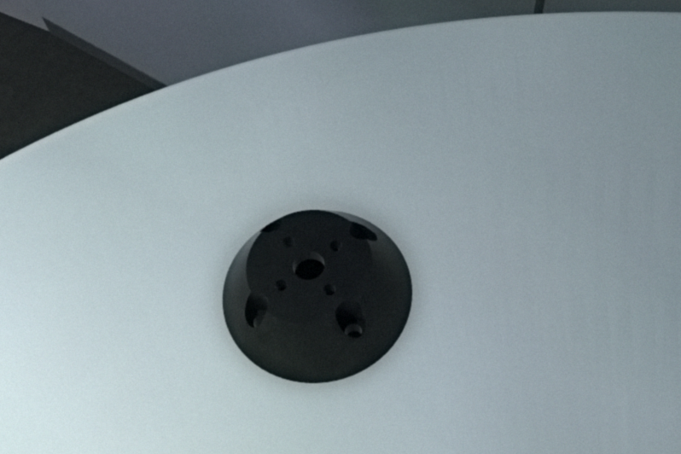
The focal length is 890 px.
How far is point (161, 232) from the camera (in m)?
0.374
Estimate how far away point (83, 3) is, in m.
1.670
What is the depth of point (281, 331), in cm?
32.2
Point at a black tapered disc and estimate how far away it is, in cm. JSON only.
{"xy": [378, 299], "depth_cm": 32.3}
